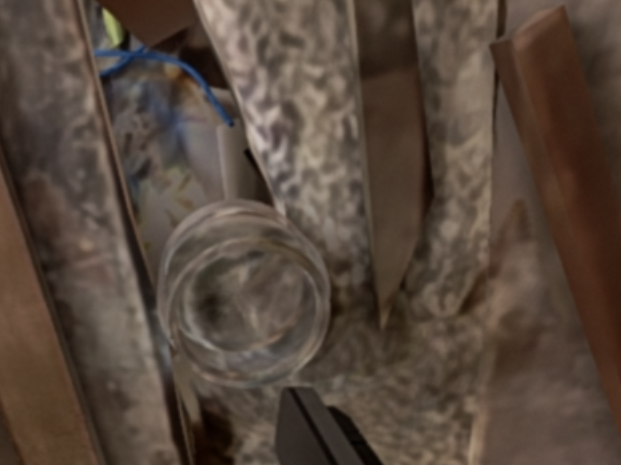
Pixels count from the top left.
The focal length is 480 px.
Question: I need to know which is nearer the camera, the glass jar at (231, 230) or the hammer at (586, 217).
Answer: glass jar

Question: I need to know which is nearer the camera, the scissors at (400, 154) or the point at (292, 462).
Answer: point at (292, 462)

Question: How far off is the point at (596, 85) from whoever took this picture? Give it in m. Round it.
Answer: 0.28

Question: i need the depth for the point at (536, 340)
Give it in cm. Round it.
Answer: 32

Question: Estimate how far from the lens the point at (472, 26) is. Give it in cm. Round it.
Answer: 26

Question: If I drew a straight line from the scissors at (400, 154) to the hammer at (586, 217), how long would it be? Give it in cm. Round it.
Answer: 9

